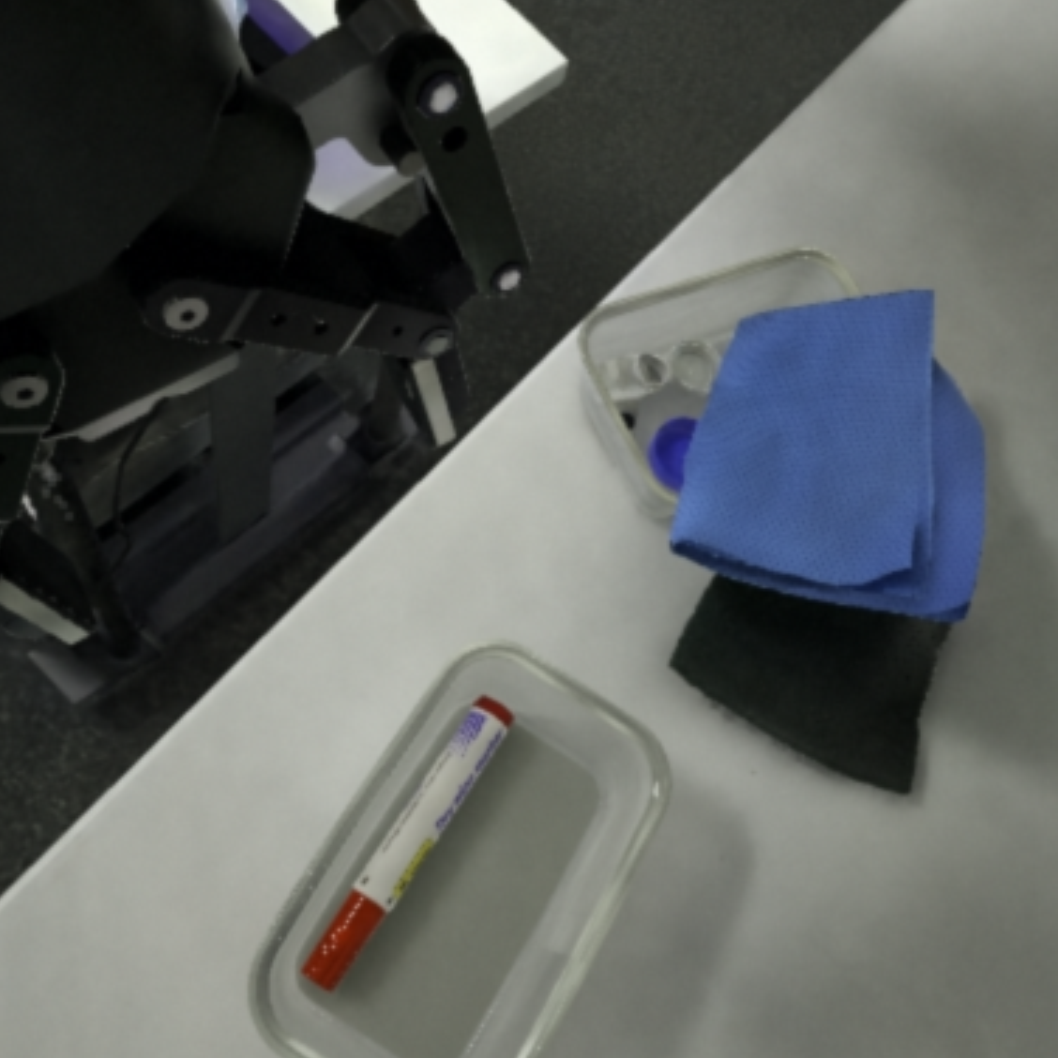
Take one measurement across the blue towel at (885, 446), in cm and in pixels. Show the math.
Physical size ≈ 13.4 cm
Opposite edges: (703, 415), (984, 464)
Size in pixels = √((984 − 703)² + (464 − 415)²) = 285 px
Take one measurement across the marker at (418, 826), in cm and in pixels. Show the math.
Physical size ≈ 9.6 cm
Opposite edges: (371, 898), (499, 703)
Size in pixels = √((499 − 371)² + (898 − 703)²) = 233 px
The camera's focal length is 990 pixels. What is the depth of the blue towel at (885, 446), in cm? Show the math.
Depth = focal length × physical size ÷ size in pixels = 990 × 13.4 ÷ 285 = 46.5 cm
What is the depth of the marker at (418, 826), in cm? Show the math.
Depth = focal length × physical size ÷ size in pixels = 990 × 9.6 ÷ 233 = 40.8 cm
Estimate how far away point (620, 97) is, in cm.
184.0
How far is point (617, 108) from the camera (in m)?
1.829
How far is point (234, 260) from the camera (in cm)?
15.7
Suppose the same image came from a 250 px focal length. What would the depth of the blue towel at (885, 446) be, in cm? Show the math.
Depth = focal length × physical size ÷ size in pixels = 250 × 13.4 ÷ 285 = 11.8 cm
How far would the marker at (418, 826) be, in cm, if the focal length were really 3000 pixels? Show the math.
Depth = focal length × physical size ÷ size in pixels = 3000 × 9.6 ÷ 233 = 123.6 cm
